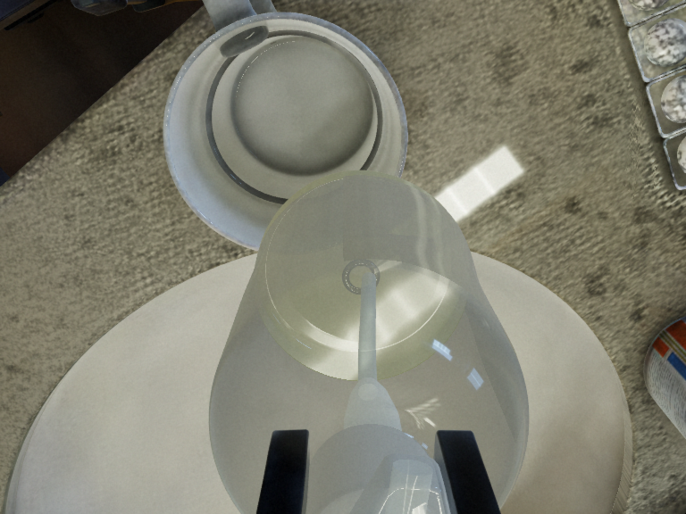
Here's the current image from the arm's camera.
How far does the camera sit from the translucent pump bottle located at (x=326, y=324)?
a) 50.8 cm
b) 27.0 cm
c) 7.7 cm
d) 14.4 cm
d
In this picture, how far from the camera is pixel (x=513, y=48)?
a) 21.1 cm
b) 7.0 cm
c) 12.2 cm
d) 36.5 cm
d
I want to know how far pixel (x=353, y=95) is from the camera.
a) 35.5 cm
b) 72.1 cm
a
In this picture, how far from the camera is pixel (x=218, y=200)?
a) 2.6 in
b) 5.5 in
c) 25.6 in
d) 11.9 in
d
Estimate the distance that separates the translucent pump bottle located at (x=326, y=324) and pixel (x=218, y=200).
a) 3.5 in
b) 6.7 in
b
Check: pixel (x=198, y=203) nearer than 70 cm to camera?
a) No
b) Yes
b
